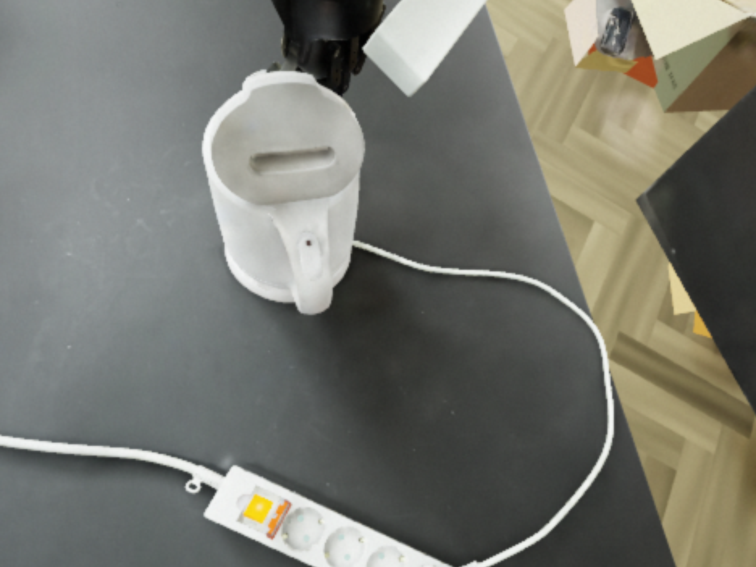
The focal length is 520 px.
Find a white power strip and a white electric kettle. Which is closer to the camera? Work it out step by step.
White power strip: pixel (333, 537), depth ≈ 49.4 cm
White electric kettle: pixel (252, 144), depth ≈ 35.3 cm
Depths: 35.3 < 49.4
Closer to the camera: white electric kettle
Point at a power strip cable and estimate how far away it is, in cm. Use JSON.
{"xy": [126, 453], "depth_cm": 47.7}
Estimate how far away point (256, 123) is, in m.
0.342
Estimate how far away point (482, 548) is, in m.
0.548
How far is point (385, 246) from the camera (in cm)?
62.5
